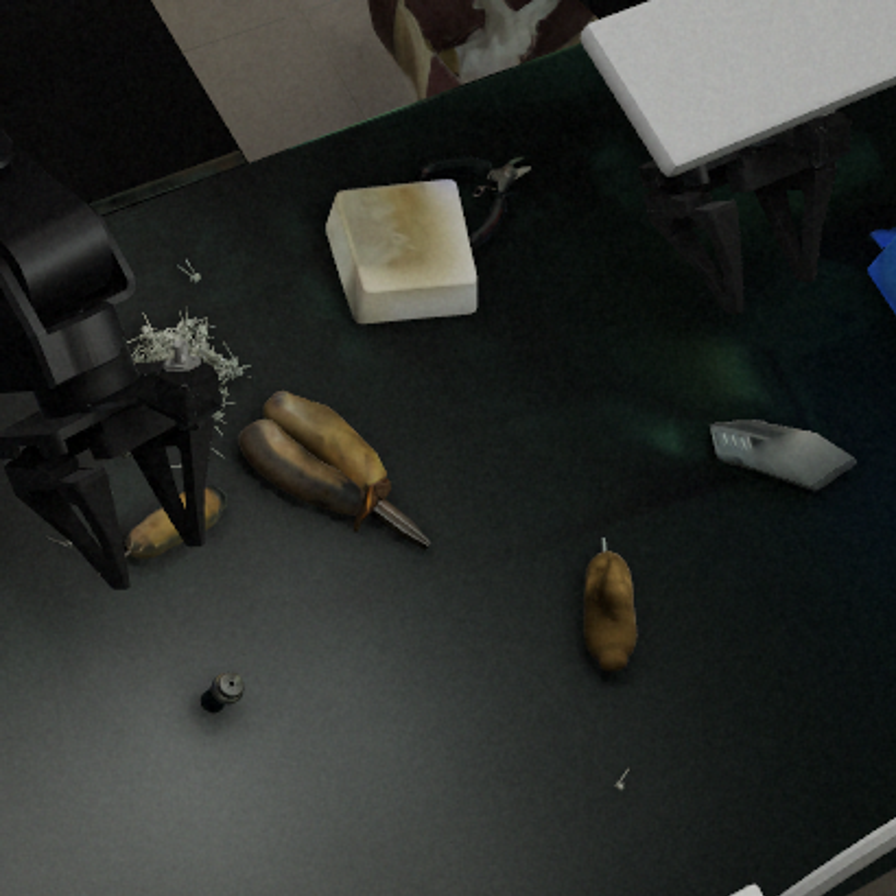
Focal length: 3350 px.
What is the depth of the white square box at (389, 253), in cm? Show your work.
Actual size ≈ 8.5 cm
Edges: (334, 260), (469, 245)
Apparent size = √((469 − 334)² + (260 − 245)²) = 136 px
Distance from the camera = focal length × actual size ÷ apparent size = 3350 × 8.5 ÷ 136 = 209.4 cm
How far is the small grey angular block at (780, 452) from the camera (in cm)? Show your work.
Actual size ≈ 3.3 cm
Edges: (773, 476), (788, 428)
Apparent size = √((788 − 773)² + (476 − 428)²) = 50 px
Distance from the camera = focal length × actual size ÷ apparent size = 3350 × 3.3 ÷ 50 = 221.1 cm
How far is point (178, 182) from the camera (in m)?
2.08
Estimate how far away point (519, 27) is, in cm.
240.3
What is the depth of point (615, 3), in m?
2.04
